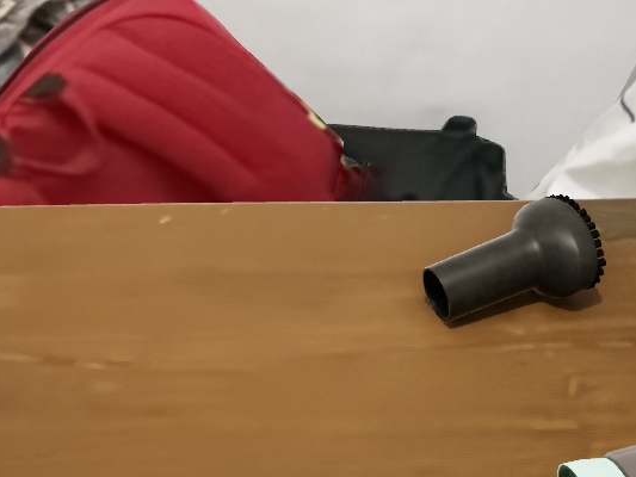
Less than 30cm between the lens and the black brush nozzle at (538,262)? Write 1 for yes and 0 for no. 0
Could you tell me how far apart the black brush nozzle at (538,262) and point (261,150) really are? 38.3cm
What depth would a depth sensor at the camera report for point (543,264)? 68.3cm
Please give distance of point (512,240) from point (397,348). 8.8cm
